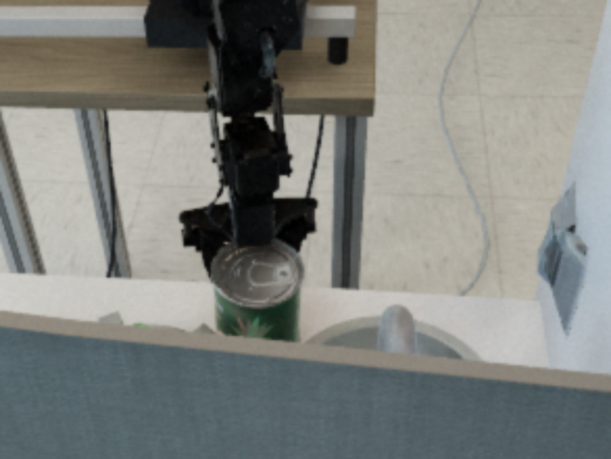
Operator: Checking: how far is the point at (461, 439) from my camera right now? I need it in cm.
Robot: 35.8 centimetres
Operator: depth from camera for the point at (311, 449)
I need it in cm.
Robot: 37.4 centimetres
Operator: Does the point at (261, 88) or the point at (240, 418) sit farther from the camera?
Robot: the point at (261, 88)
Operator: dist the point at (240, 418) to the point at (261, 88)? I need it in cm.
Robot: 28.7 centimetres
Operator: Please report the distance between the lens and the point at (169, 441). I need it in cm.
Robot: 38.2 centimetres
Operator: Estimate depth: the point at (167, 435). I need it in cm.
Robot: 37.9 centimetres
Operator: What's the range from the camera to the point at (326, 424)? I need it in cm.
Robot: 36.2 centimetres
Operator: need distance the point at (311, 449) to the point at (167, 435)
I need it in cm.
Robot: 5.9 centimetres
